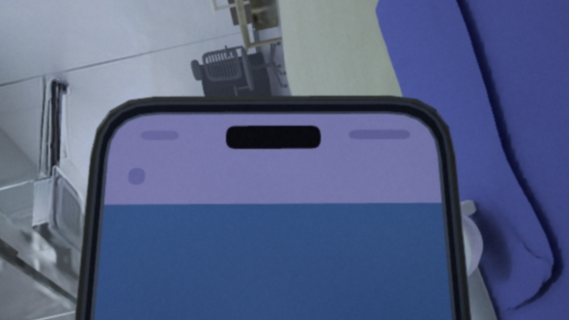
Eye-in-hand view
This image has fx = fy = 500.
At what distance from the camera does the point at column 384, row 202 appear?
4.0 in

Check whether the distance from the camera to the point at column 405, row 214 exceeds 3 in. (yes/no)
yes

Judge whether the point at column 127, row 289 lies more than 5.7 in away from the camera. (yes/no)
no

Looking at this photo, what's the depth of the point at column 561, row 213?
11.4 in

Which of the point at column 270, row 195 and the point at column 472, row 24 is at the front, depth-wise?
the point at column 270, row 195

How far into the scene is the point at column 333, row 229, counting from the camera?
3.9 in

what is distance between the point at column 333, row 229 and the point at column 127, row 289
1.7 in

